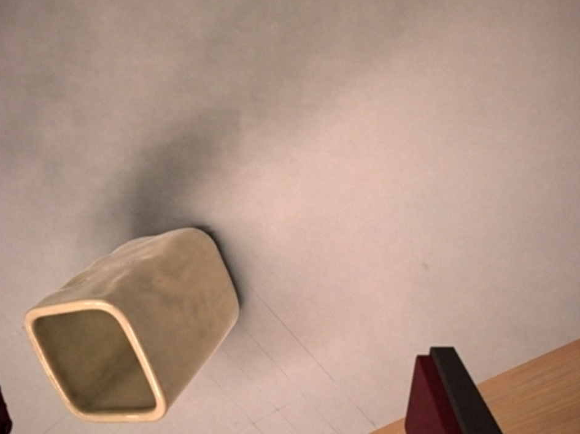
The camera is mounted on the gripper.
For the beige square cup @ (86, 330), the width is 13 cm.
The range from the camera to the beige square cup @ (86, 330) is 34 cm.
